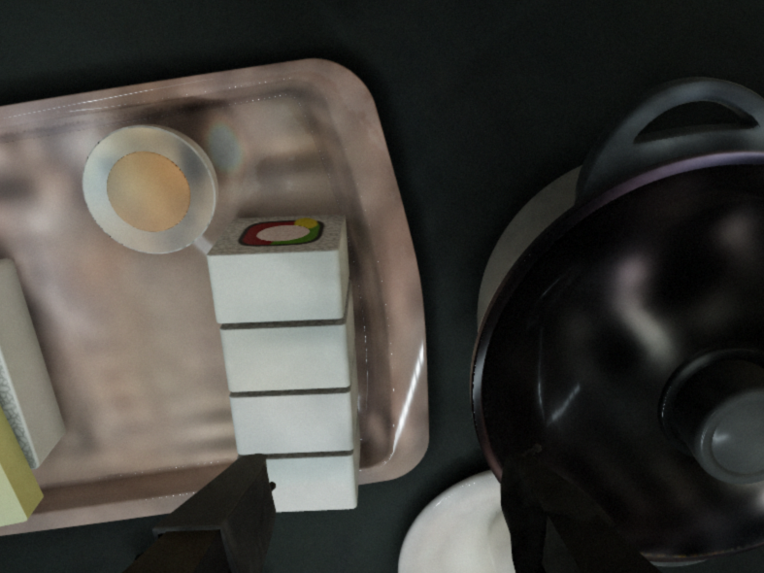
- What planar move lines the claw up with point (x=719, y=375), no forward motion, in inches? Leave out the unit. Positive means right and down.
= 3.0, -0.6
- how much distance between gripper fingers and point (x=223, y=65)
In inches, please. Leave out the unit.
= 5.2
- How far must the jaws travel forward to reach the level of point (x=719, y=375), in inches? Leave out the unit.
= 0.6
